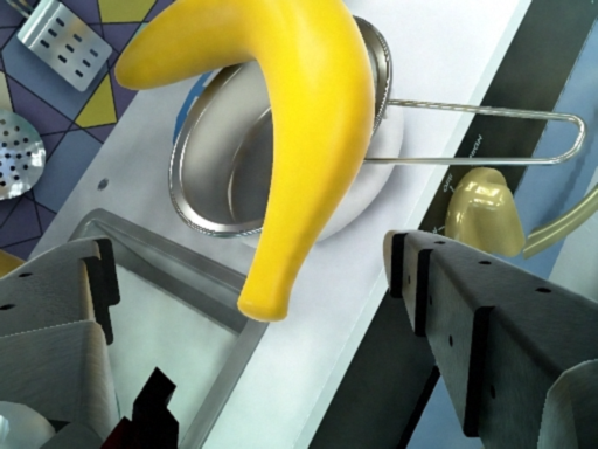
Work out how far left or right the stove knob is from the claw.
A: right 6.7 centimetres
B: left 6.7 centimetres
A
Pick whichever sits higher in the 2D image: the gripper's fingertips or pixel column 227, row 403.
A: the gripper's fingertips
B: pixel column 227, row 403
A
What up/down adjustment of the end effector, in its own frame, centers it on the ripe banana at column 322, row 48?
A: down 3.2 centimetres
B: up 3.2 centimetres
B
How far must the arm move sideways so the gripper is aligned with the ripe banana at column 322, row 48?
Right 0.6 centimetres
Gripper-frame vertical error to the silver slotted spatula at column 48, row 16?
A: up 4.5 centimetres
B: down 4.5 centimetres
A
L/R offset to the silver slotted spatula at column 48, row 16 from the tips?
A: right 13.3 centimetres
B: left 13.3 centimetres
B
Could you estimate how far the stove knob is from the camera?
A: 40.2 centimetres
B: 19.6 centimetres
B
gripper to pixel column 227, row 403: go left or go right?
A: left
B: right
A
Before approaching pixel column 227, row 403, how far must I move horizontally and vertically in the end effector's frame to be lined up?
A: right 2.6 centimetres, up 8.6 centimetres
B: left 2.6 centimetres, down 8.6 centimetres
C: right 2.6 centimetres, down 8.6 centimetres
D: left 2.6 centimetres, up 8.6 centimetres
B
